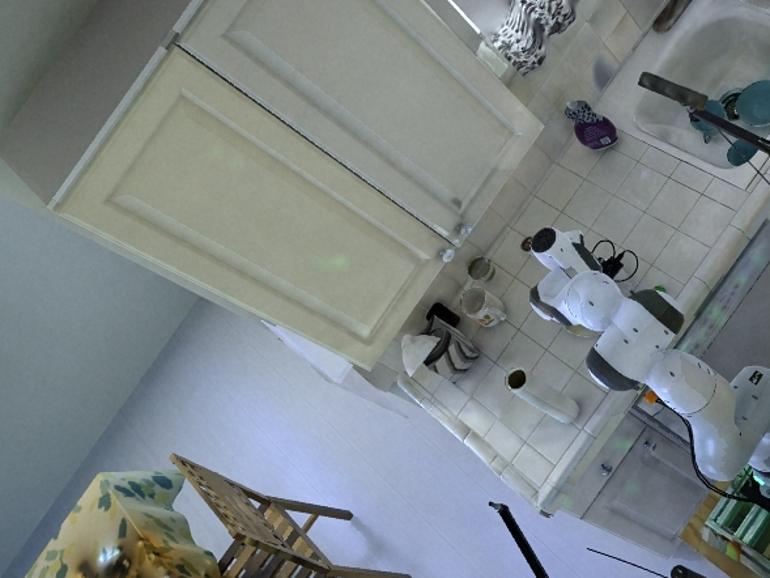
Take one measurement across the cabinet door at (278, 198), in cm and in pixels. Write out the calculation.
True span ≈ 34.7 cm
Edge pixels: (213, 292), (315, 146)
Span in pixels = √((315 - 213)² + (292 - 146)²) = 178 px
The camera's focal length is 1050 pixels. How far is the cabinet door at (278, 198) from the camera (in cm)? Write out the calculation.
Distance from the camera = focal length · true span / span in pixels = 1050 · 34.7 / 178 = 204.7 cm
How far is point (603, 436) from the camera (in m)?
2.620
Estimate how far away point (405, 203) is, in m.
2.280
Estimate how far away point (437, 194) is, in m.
2.337
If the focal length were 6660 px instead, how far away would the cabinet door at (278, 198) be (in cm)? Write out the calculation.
Distance from the camera = focal length · true span / span in pixels = 6660 · 34.7 / 178 = 1298.3 cm
